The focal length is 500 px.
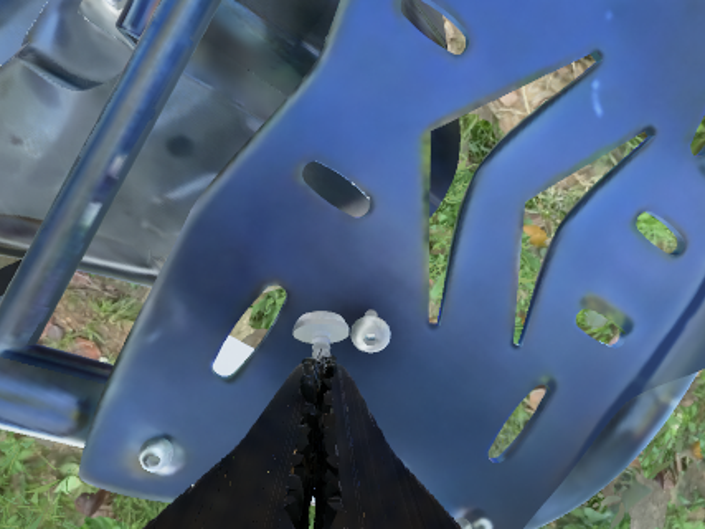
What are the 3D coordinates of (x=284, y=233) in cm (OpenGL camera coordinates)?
(-2.0, 0.9, -14.5)

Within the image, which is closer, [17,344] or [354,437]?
[354,437]

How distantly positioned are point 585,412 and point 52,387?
0.568ft

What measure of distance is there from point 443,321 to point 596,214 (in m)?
0.061

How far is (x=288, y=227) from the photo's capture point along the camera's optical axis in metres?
0.145

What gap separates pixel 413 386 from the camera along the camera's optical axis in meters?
0.164

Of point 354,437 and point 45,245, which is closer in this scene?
point 354,437

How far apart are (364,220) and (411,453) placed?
80 millimetres

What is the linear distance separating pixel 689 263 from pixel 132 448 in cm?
19.2

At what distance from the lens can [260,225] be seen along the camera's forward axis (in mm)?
143

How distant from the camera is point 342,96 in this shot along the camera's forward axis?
14.2cm

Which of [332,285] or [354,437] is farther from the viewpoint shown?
[332,285]

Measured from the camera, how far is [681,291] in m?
0.179

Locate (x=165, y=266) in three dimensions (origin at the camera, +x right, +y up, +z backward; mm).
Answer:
(-52, -1, -139)

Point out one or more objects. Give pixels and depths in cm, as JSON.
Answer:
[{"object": "screw", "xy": [324, 326], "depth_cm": 9.7}]

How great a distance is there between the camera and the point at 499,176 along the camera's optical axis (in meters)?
0.156

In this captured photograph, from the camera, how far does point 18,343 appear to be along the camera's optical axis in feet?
0.479

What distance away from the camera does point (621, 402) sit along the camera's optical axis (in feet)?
0.597
